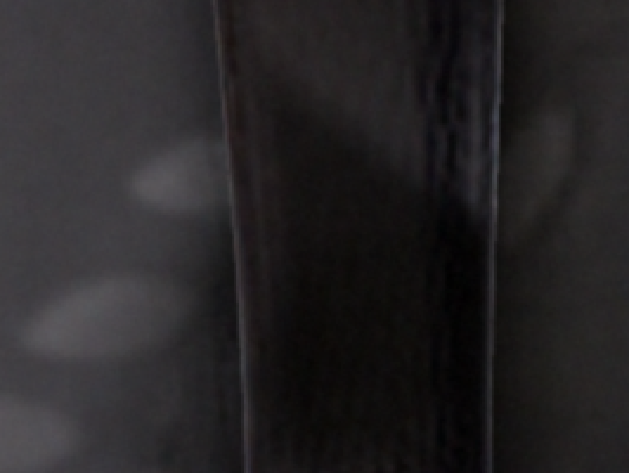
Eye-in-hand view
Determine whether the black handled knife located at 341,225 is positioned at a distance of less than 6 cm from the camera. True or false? False.
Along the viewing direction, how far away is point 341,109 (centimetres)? 10 cm.
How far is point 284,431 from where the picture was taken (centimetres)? 10 cm.
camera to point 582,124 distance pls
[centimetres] 11 cm.
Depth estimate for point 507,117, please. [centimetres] 11 cm.
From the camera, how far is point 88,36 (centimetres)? 11 cm.
